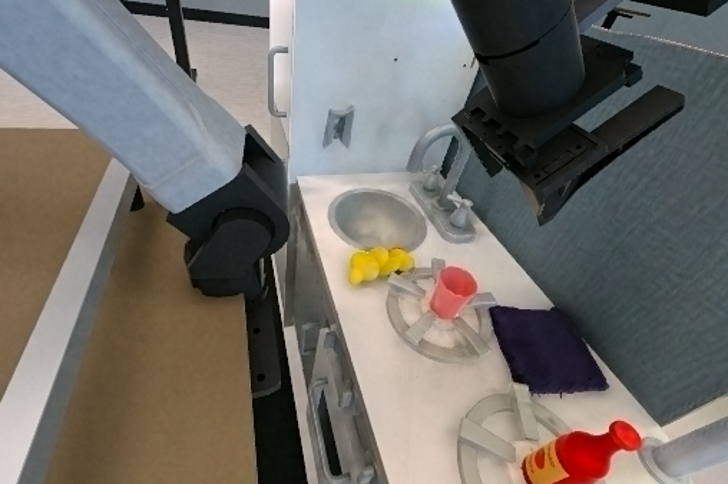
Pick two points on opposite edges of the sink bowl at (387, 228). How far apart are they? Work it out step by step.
Physical size ≈ 16.0 cm
Opposite edges: (328, 214), (426, 228)
Size in the image = √((426 - 328)² + (228 - 214)²) = 99 px
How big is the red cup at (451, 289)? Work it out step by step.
Physical size ≈ 6.1 cm
Opposite edges: (433, 310), (468, 272)
Size in the image = √((468 - 433)² + (310 - 272)²) = 52 px
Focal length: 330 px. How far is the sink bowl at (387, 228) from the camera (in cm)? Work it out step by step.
Depth = focal length · physical size / size in the image = 330 · 16.0 / 99 = 53.3 cm
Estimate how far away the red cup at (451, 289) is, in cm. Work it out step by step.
Depth = focal length · physical size / size in the image = 330 · 6.1 / 52 = 38.7 cm
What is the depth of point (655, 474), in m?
0.30
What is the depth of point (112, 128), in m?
0.17
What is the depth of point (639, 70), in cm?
20.4
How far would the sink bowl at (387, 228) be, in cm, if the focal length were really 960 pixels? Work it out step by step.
Depth = focal length · physical size / size in the image = 960 · 16.0 / 99 = 155.2 cm
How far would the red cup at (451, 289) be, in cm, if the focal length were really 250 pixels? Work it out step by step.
Depth = focal length · physical size / size in the image = 250 · 6.1 / 52 = 29.3 cm
